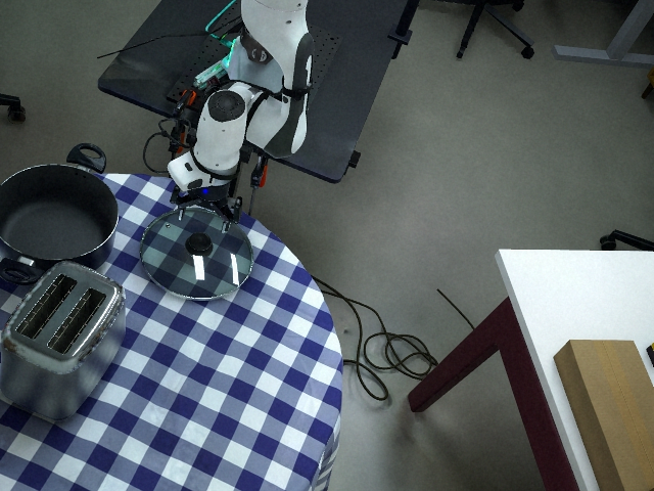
[INFO] the office chair located at [19, 112] / the desk chair located at [625, 237] distance: 2.27 metres
[INFO] the silver toaster located at [36, 343] observed depth: 1.36 metres
[INFO] the office chair located at [19, 112] distance from lens: 2.80 metres
[INFO] the spot at pixel [445, 188]–the silver toaster located at [36, 343] distance: 2.09 metres
[INFO] farther of the desk chair located at [625, 237] and the spot at pixel [409, 469]: the desk chair located at [625, 237]
[INFO] the spot at pixel [518, 310] z distance from camera: 1.93 metres
[INFO] sensor-to-spot at pixel [50, 392] distance: 1.40 metres
